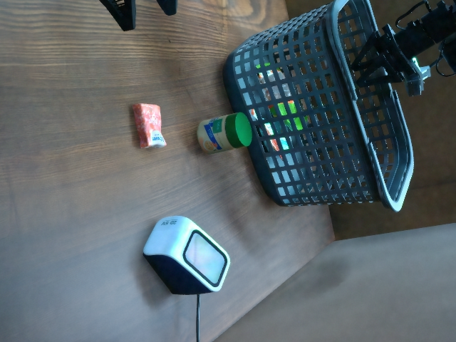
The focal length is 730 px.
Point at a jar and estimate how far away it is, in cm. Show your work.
Location: (214, 142)
Edge pixels: (211, 119), (218, 153)
Size in pixels = √((218 − 211)² + (153 − 119)²) = 35 px
Real size ≈ 6.5 cm
Depth = focal length × real size / size in pixels = 730 × 6.5 / 35 = 135.6 cm
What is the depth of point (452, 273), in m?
1.362
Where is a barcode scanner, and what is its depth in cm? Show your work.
Location: (197, 266)
Edge pixels: (153, 229), (218, 290)
Size in pixels = √((218 − 153)² + (290 − 229)²) = 89 px
Real size ≈ 14.4 cm
Depth = focal length × real size / size in pixels = 730 × 14.4 / 89 = 118.1 cm
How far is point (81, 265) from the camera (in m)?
1.017
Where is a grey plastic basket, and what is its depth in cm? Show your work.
Location: (238, 87)
Edge pixels: (289, 20), (344, 203)
Size in pixels = √((344 − 289)² + (203 − 20)²) = 191 px
Real size ≈ 38.8 cm
Depth = focal length × real size / size in pixels = 730 × 38.8 / 191 = 148.3 cm
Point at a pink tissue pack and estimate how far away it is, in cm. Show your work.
Location: (149, 132)
Edge pixels: (145, 104), (153, 148)
Size in pixels = √((153 − 145)² + (148 − 104)²) = 45 px
Real size ≈ 7.5 cm
Depth = focal length × real size / size in pixels = 730 × 7.5 / 45 = 121.7 cm
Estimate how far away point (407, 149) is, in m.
1.647
